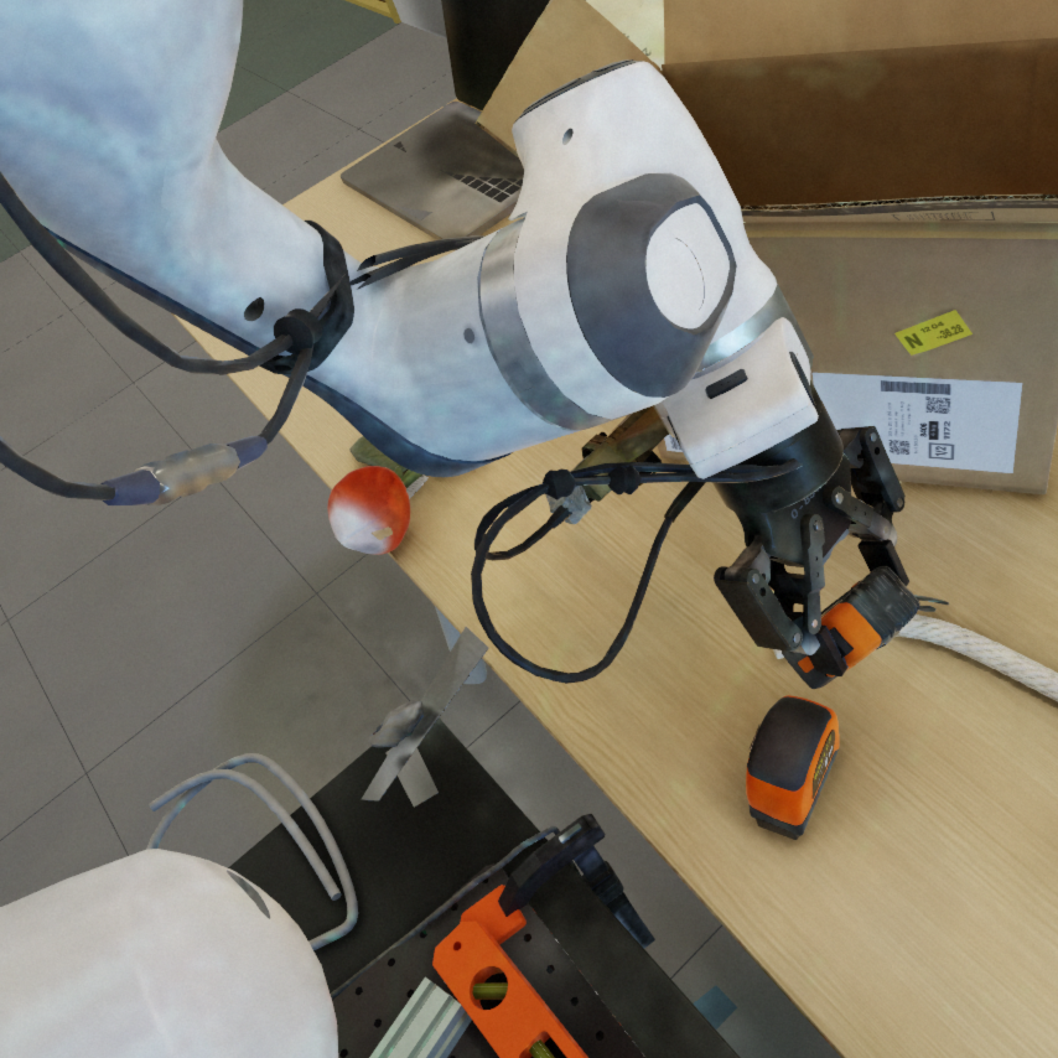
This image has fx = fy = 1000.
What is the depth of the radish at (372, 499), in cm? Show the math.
True size ≈ 6.9 cm
Edge pixels: (337, 484), (409, 516)
Apparent size = sqrt((409 - 337)^2 + (516 - 484)^2) = 79 px
Distance = focal length * true size / apparent size = 1000 * 6.9 / 79 = 87.3 cm
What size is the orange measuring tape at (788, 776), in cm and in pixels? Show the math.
True size ≈ 9.4 cm
Edge pixels: (762, 827), (813, 701)
Apparent size = sqrt((813 - 762)^2 + (827 - 701)^2) = 136 px
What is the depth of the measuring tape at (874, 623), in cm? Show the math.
True size ≈ 3.7 cm
Edge pixels: (861, 580), (896, 634)
Apparent size = sqrt((896 - 861)^2 + (634 - 580)^2) = 64 px
Distance = focal length * true size / apparent size = 1000 * 3.7 / 64 = 57.8 cm
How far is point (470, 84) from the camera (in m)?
1.374
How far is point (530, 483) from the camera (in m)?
0.936
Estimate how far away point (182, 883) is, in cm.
25.6
